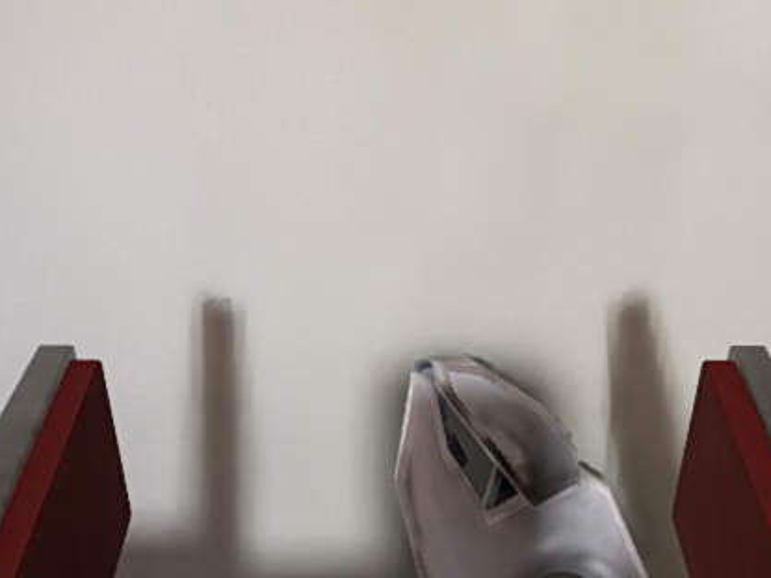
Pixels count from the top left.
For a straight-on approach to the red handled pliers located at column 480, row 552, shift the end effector 13 millimetres to the right and 63 millimetres down.
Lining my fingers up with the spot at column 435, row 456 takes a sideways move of 6 millimetres to the right.
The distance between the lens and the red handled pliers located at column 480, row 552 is 167 millimetres.
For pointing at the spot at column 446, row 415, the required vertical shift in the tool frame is down.
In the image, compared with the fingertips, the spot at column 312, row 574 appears lower.
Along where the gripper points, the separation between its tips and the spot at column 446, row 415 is 48 millimetres.
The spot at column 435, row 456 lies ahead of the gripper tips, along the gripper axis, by 42 millimetres.
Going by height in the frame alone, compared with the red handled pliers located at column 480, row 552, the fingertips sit higher.
